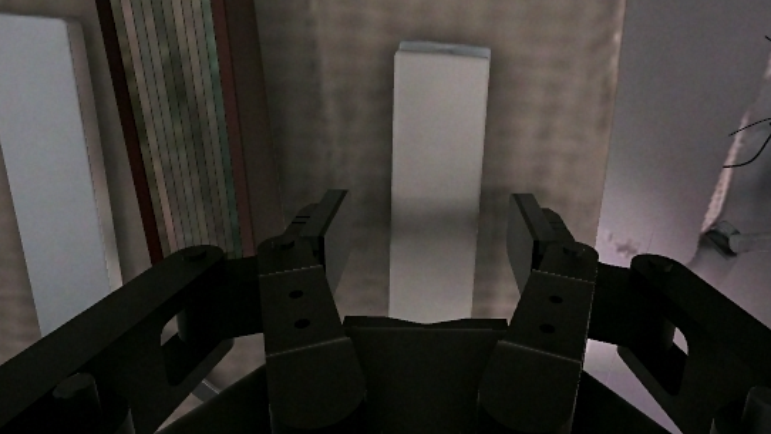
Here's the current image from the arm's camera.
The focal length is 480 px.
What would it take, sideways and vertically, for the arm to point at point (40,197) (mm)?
134 to the left / 5 up
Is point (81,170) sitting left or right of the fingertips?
left
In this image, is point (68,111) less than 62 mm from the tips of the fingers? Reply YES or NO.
NO
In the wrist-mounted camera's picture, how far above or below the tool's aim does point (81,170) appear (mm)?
15 up
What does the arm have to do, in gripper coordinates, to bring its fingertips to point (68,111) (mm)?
118 to the left / 35 up / 11 forward
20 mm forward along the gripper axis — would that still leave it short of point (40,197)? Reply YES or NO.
NO
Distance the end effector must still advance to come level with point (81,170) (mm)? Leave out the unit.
10
